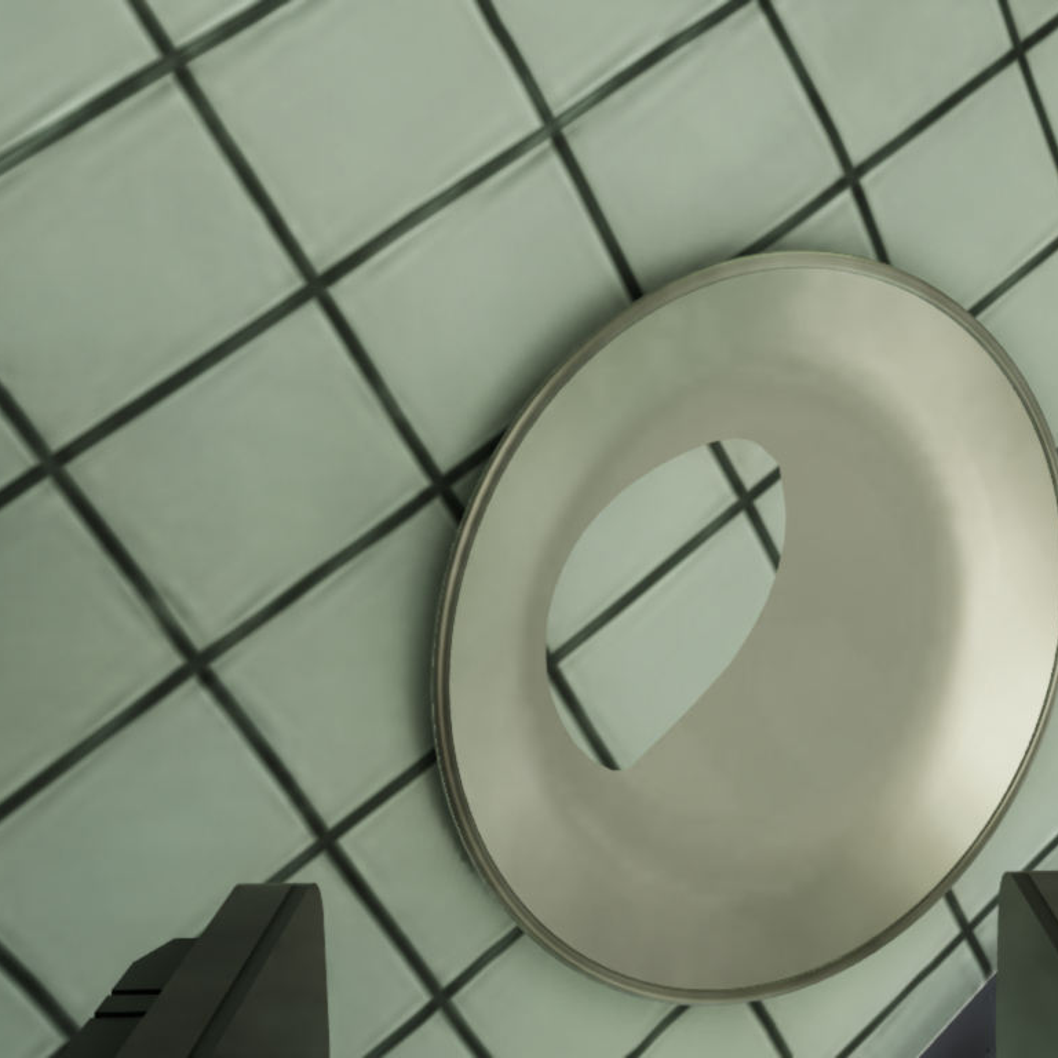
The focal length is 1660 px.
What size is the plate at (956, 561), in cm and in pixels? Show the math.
Actual size ≈ 13.4 cm
Edges: (609, 987), (896, 268)
Apparent size = √((896 - 609)² + (987 - 268)²) = 774 px
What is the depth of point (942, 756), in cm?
32.4
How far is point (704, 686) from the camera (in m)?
0.295
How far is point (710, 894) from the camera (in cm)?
30.1
